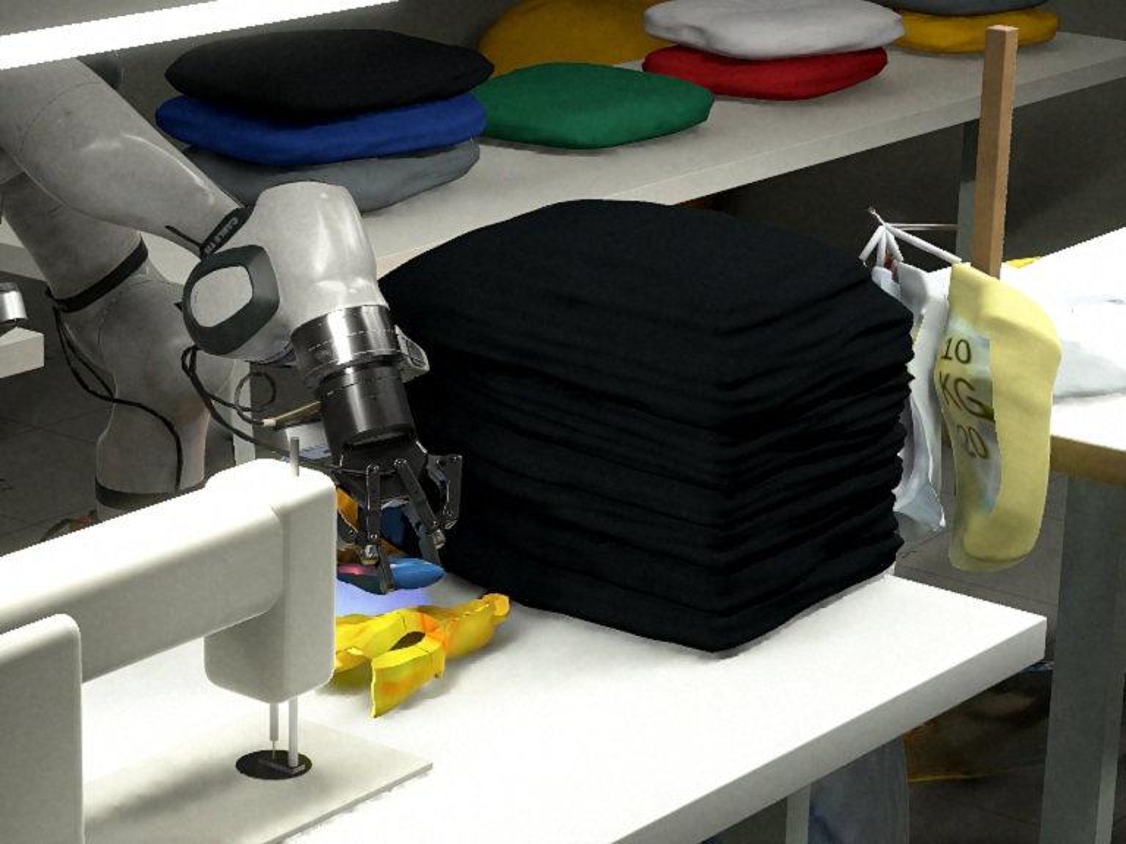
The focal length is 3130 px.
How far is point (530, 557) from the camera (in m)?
2.821
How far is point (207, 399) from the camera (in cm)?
268.4
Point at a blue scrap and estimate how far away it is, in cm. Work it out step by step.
Position in the image: (405, 578)
Edge pixels: (393, 575), (444, 571)
Size in the image = sqrt((444 - 393)^2 + (575 - 571)^2) = 51 px
Physical size: about 4.3 cm
Depth = focal length * physical size / size in the image = 3130 * 4.3 / 51 = 263.9 cm
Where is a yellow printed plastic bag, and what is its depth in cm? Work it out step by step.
Position in the image: (991, 513)
Edge pixels: (975, 571), (1006, 282)
Size in the image = sqrt((1006 - 975)^2 + (571 - 282)^2) = 291 px
Physical size: about 30.1 cm
Depth = focal length * physical size / size in the image = 3130 * 30.1 / 291 = 323.8 cm
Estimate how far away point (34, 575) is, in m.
2.156
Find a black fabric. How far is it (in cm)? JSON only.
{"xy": [610, 602], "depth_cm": 276.2}
